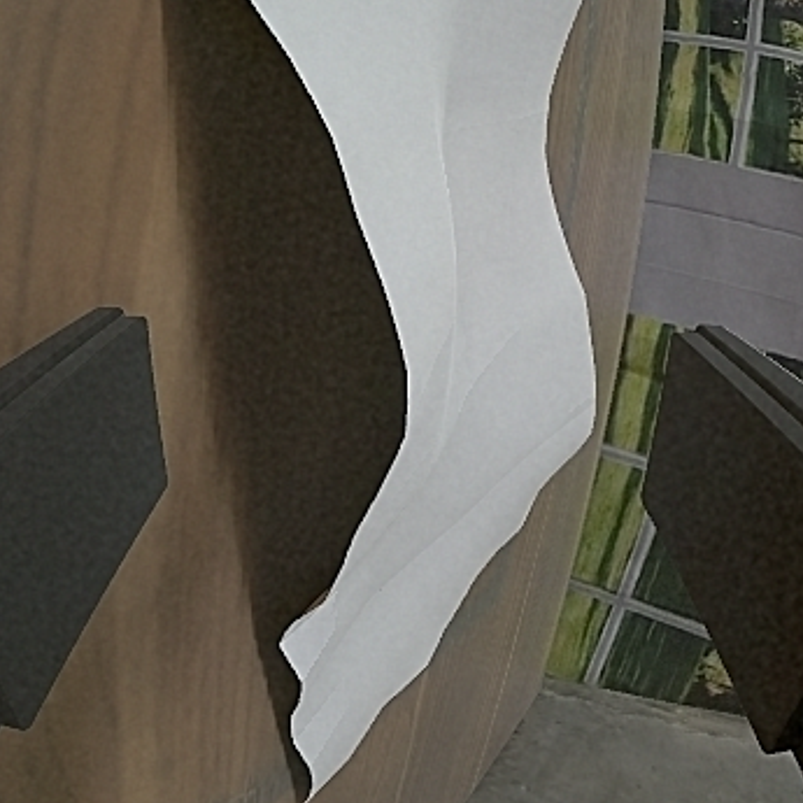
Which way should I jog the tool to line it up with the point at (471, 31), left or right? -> Right, that's it.
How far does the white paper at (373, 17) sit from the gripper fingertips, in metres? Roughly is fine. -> 0.08 m in a straight line.
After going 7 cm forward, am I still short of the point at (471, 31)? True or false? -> true
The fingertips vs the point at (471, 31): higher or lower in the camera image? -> The fingertips are lower in the camera image.
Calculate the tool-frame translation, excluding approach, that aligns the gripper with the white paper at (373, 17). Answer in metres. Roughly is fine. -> It's 0.01 m left and 0.05 m up in the gripper's frame.
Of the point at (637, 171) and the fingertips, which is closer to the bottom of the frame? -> The fingertips are nearer the bottom of the frame than the point at (637, 171).
